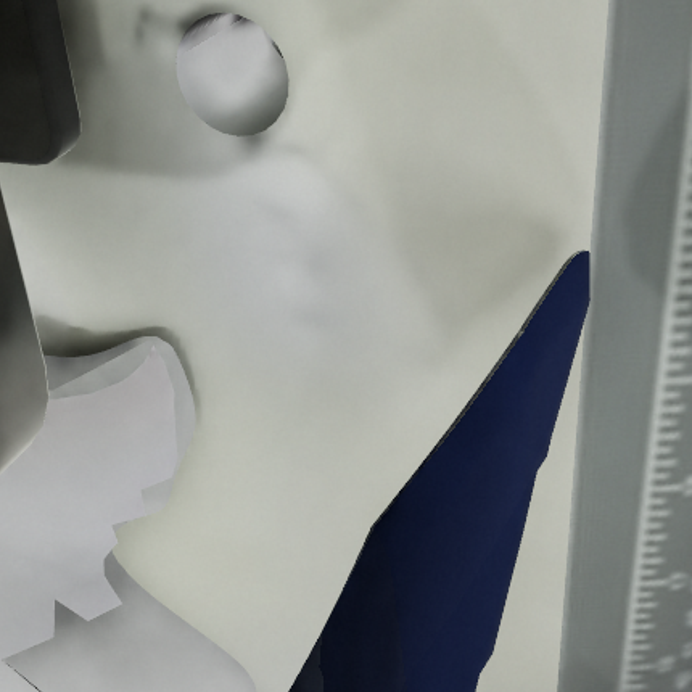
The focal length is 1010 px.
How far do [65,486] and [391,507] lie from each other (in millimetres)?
140

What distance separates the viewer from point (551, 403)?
0.159 metres

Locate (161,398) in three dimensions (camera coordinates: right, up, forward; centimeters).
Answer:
(-4.0, -1.1, 22.0)

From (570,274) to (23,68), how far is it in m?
0.109

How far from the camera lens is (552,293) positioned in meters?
0.147

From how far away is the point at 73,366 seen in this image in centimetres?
22.9

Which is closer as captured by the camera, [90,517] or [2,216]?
[2,216]

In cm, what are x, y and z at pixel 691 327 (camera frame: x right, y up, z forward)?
(6.1, 0.3, 18.4)

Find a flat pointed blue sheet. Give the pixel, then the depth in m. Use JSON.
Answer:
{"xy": [403, 623], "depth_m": 0.125}

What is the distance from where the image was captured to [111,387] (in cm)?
21.9

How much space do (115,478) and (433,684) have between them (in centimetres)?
11.3

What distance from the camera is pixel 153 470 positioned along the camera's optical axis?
0.230m

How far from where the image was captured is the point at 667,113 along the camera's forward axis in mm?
163

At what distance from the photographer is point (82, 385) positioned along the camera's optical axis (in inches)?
8.79

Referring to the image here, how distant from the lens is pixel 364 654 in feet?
0.368

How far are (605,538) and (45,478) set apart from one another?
0.407 feet
